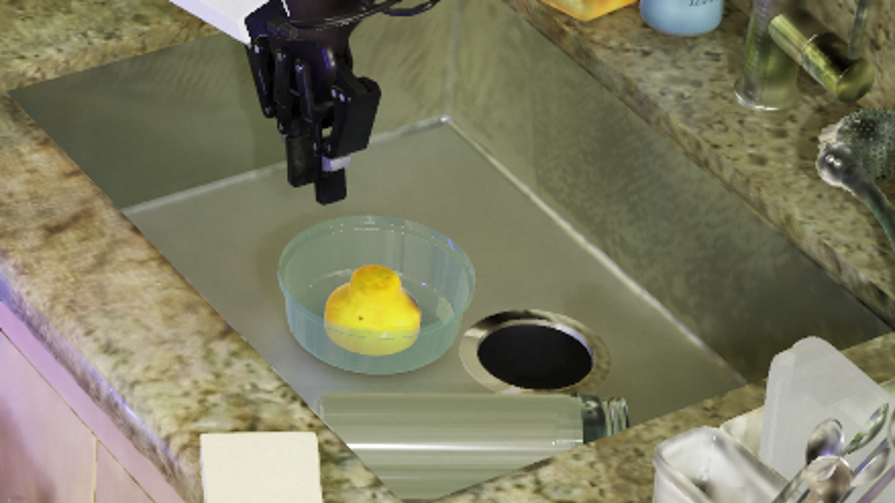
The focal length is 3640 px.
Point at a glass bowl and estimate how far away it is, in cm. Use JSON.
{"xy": [423, 247], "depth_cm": 255.3}
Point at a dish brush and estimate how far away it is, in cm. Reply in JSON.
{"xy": [877, 143], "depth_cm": 240.5}
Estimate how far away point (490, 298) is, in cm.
257.6
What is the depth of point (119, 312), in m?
2.262
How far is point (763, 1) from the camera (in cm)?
246.7
